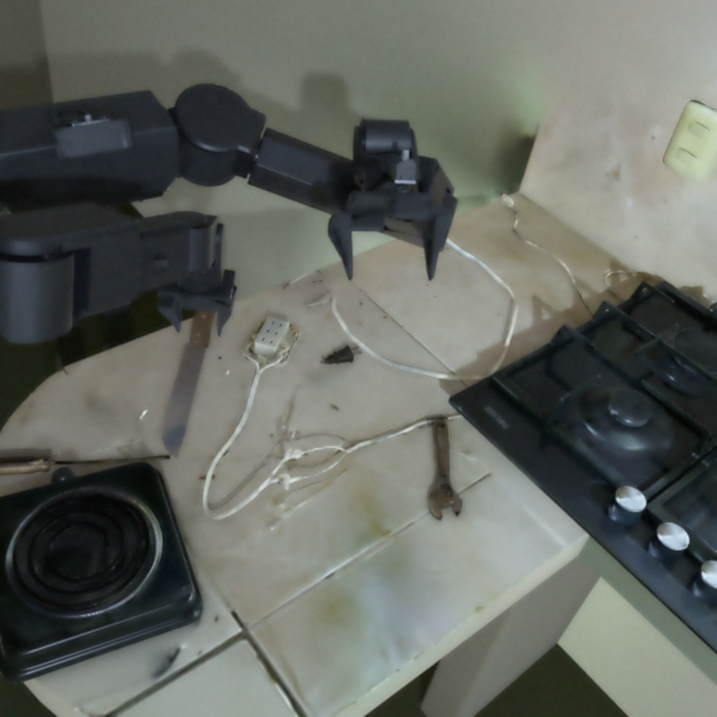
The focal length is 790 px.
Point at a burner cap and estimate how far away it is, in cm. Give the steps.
Location: (631, 407)
Opposite edges: (611, 395), (651, 415)
Span in pixels = √((651 − 611)² + (415 − 395)²) = 45 px
Physical span ≈ 6.0 cm
Distance from the camera = focal length × physical span ÷ span in pixels = 790 × 6.0 ÷ 45 = 105.3 cm
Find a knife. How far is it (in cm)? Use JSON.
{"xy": [177, 413], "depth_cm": 110.6}
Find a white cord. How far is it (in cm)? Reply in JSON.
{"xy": [281, 479], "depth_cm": 99.8}
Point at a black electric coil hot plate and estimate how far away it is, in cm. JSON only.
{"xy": [89, 591], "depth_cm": 84.6}
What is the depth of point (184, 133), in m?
1.14
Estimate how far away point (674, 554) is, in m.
0.95
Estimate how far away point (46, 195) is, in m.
1.08
